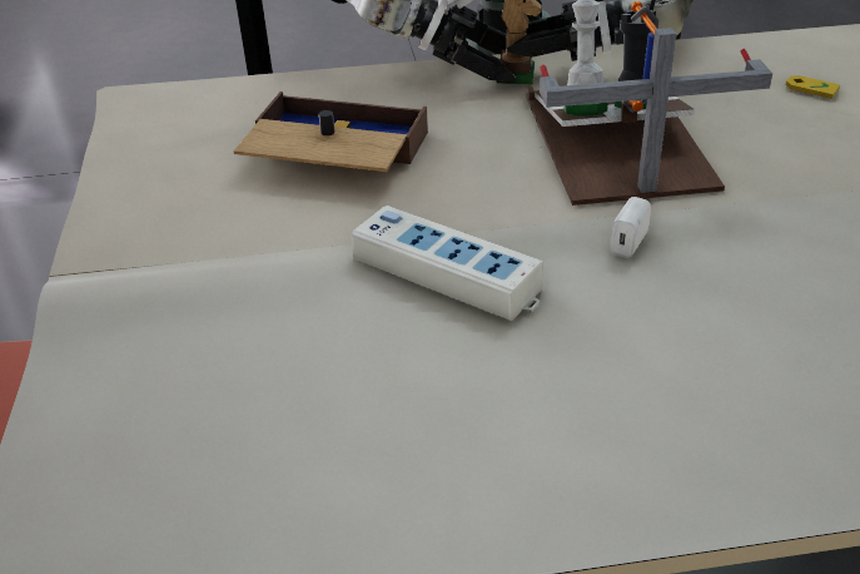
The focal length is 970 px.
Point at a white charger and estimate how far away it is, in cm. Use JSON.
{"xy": [630, 224], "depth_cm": 89.1}
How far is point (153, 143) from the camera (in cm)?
110.1
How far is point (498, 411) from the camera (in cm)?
76.1
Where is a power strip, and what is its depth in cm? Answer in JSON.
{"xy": [453, 255], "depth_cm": 87.1}
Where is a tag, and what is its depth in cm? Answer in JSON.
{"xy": [800, 85], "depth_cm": 117.1}
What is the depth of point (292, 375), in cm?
79.8
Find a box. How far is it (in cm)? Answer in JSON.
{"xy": [282, 129], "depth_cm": 105.2}
